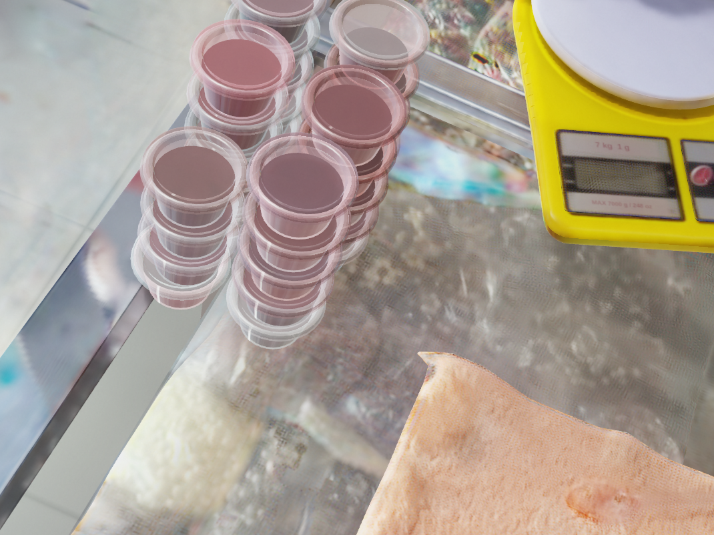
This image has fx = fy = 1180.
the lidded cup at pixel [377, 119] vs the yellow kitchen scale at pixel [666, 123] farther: the yellow kitchen scale
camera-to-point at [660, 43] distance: 70.7cm
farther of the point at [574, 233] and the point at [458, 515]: the point at [574, 233]
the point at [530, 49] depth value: 70.5cm
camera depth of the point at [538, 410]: 57.8cm
